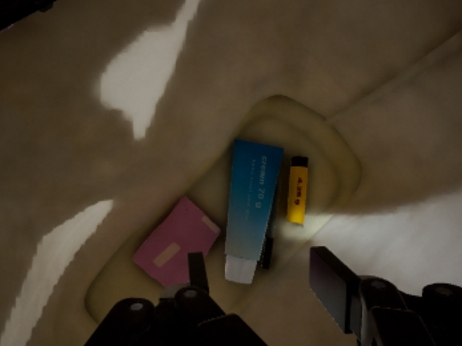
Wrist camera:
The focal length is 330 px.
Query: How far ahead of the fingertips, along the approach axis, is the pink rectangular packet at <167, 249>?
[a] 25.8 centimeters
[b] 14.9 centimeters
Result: b
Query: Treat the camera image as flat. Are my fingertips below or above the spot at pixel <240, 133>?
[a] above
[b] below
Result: b
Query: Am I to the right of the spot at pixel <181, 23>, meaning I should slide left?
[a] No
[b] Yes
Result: b
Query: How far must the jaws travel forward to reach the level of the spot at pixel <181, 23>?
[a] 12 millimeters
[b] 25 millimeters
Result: a
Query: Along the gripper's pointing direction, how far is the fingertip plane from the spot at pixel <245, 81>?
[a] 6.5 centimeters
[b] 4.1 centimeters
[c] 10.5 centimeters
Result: c
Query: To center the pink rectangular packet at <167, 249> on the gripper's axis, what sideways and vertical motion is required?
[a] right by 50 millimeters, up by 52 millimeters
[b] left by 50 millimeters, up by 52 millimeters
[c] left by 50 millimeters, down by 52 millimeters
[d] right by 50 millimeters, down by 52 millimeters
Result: c
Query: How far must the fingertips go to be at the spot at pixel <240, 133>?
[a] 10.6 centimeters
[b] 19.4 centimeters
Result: b
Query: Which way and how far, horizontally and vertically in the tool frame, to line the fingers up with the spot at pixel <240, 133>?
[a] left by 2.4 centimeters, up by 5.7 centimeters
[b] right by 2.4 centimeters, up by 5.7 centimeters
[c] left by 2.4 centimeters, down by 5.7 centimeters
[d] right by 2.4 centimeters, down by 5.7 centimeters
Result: b
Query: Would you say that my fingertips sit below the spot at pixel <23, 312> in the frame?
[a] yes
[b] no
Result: b
